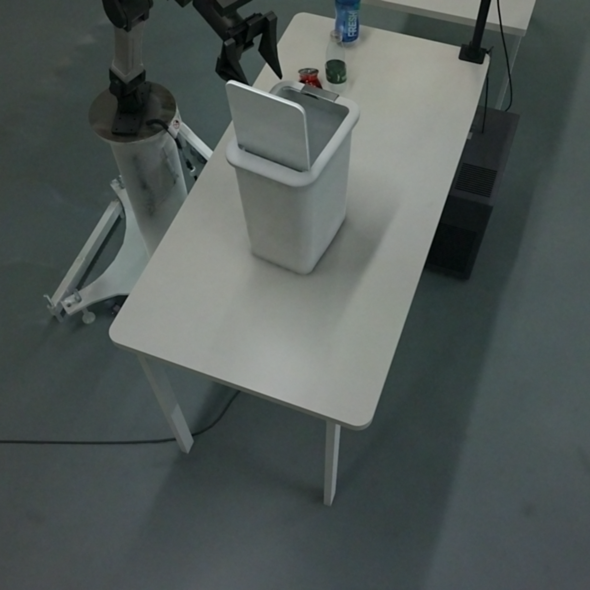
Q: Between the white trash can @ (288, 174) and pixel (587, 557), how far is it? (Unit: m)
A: The distance is about 1.43 m.
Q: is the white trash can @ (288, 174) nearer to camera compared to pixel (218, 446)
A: yes
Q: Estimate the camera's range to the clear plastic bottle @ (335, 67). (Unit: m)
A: Maybe 1.82 m.
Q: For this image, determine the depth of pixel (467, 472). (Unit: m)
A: 2.09 m or so.
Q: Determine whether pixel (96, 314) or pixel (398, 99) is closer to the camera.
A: Pixel (398, 99) is nearer the lens.
